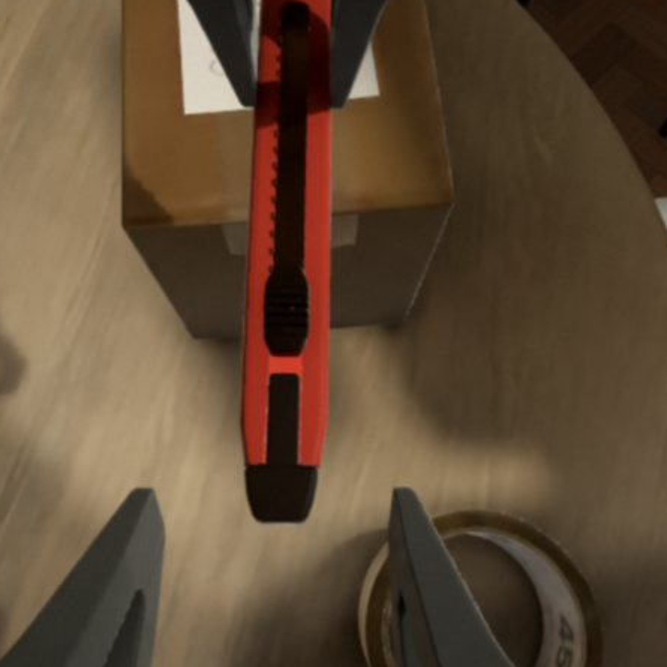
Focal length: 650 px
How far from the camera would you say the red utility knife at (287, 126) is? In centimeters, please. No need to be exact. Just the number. 14
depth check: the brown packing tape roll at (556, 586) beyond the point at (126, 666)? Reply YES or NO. YES
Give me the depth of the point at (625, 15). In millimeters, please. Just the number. 1352
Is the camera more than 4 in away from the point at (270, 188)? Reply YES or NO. YES
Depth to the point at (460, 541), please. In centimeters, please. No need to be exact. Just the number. 31
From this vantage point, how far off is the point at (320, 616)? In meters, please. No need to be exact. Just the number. 0.29
